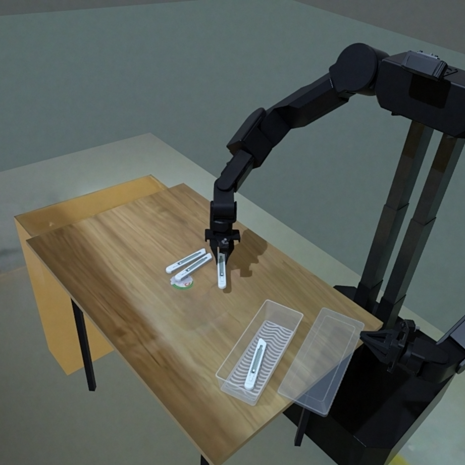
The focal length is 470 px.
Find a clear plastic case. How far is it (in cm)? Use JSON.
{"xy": [286, 320], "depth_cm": 126.7}
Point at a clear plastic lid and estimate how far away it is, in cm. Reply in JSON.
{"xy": [328, 355], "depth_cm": 108.3}
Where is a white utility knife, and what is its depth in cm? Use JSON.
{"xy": [250, 386], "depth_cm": 110.0}
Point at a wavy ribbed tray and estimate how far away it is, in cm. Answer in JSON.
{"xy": [266, 355], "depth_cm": 118.8}
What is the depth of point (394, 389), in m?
1.72
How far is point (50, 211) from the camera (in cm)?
162.8
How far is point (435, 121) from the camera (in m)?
1.10
